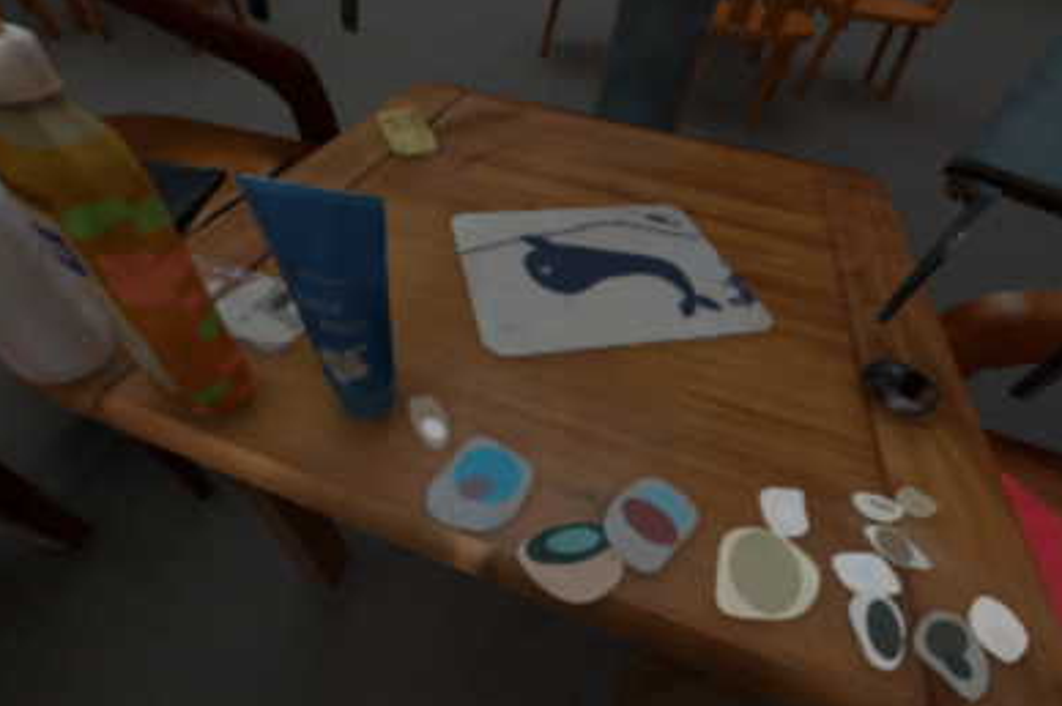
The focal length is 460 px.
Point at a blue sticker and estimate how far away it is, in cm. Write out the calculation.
Location: (485, 466)
Opposite edges: (454, 527), (506, 449)
Span in the image = √((506 − 454)² + (527 − 449)²) = 94 px
True span ≈ 6.2 cm
Depth = focal length × true span / span in the image = 460 × 6.2 / 94 = 30.3 cm
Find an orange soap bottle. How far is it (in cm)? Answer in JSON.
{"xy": [78, 181], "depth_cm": 18.9}
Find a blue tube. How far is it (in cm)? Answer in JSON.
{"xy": [346, 321], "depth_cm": 25.2}
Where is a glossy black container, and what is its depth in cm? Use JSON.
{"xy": [890, 376], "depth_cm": 35.3}
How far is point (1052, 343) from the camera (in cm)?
49.1
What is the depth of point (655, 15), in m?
0.748
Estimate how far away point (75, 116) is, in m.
0.192
